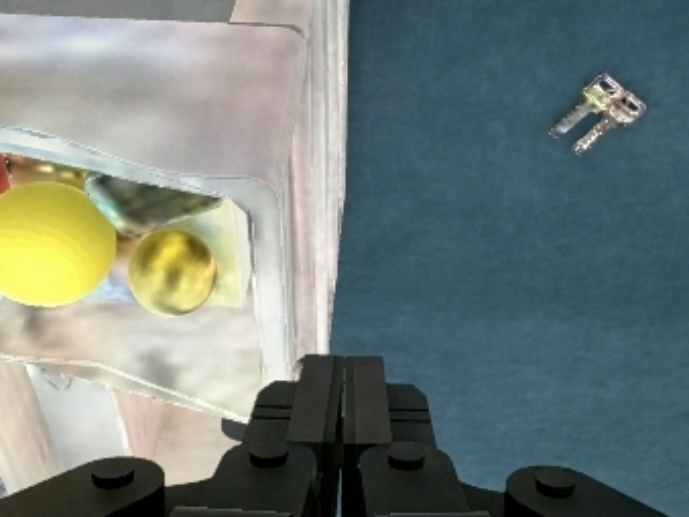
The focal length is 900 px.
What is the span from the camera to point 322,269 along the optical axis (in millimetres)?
358

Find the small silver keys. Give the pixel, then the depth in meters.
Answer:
[616,110], 0.452 meters

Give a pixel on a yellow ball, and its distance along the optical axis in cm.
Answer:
(41, 255), 21.7 cm

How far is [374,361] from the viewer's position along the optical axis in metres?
0.154

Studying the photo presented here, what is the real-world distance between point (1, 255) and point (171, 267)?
4.0cm

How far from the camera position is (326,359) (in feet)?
0.507

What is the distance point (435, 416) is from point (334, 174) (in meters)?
0.292

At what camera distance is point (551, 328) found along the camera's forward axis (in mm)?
575

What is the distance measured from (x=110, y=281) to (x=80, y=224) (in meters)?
0.043

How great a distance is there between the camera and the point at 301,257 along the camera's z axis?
0.357 metres

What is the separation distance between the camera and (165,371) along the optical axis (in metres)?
0.254

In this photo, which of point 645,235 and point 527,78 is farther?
point 645,235

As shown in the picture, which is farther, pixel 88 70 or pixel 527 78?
pixel 527 78

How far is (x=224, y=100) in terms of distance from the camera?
0.202 meters

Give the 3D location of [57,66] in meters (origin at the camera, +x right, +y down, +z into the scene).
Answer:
(-0.066, -0.045, 0.211)

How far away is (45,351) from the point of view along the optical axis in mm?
259

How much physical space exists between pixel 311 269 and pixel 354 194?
14.8cm

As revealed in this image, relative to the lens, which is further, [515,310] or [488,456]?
[488,456]

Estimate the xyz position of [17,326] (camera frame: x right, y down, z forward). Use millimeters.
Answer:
(-93, 19, 265)
